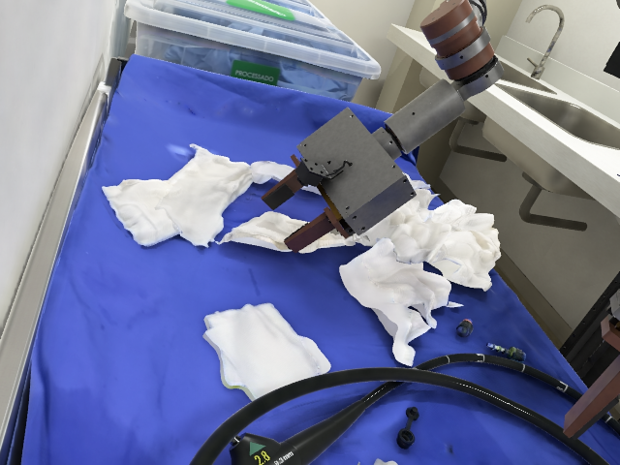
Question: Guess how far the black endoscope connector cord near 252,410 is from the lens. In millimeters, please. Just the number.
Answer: 365

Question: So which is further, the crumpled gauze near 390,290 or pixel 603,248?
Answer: pixel 603,248

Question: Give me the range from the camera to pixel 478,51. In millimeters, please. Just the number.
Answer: 547

